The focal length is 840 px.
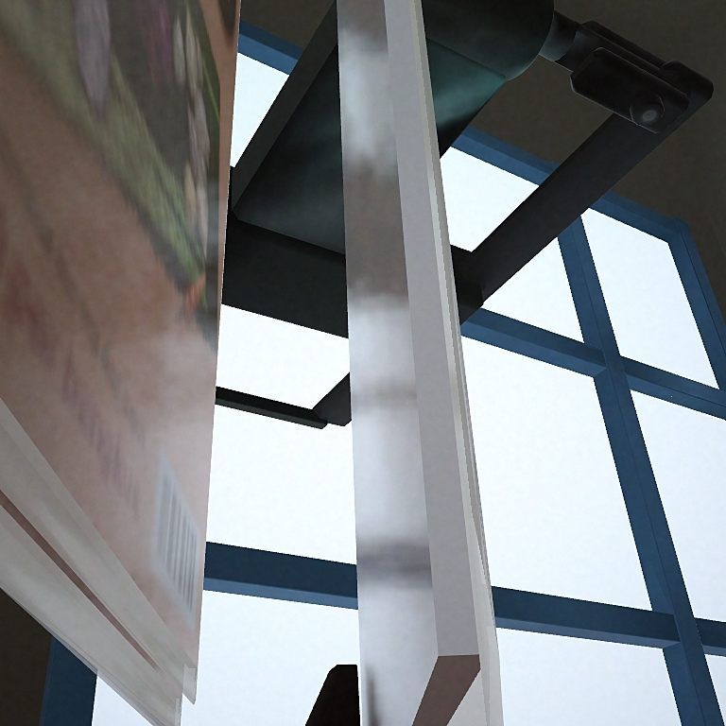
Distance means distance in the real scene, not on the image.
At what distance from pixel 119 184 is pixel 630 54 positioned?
13.16 inches

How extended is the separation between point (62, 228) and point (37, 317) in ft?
0.034

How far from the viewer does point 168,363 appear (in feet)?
0.372

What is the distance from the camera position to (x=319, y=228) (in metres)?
0.424

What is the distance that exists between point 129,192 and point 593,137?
1.162 feet

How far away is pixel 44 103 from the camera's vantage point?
0.068m

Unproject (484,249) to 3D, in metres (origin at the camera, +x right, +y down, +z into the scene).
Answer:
(0.068, -0.063, 0.469)

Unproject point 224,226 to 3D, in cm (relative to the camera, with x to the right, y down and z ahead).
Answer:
(-2.8, -2.8, 17.3)

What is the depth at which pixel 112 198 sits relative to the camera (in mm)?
87

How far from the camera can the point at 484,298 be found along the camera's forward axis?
1.642 feet

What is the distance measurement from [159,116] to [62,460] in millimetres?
59

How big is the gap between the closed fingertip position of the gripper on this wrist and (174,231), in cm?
6.9

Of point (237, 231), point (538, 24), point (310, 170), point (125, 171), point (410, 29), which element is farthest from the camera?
point (237, 231)

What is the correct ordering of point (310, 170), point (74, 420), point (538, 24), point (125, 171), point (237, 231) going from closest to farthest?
point (74, 420), point (125, 171), point (538, 24), point (310, 170), point (237, 231)

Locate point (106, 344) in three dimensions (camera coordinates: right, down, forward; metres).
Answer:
(-0.025, -0.002, 0.084)

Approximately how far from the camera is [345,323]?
486mm

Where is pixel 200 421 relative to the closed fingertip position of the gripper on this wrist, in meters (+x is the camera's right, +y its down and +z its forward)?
(-0.027, -0.034, 0.031)

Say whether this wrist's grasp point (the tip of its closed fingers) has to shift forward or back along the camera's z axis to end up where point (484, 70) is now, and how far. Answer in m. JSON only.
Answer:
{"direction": "forward", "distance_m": 0.245}

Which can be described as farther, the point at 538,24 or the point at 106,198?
the point at 538,24

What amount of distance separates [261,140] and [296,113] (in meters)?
0.037

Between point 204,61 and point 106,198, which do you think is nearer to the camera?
point 106,198

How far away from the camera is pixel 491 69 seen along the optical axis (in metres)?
0.352

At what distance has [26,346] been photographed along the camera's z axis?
0.205ft

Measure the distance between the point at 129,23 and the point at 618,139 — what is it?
13.61 inches

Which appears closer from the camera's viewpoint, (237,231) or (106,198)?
(106,198)

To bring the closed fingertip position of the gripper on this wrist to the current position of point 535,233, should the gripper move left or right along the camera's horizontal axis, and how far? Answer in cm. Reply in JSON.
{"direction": "right", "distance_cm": 9.3}

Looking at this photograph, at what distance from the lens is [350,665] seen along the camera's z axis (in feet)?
0.335
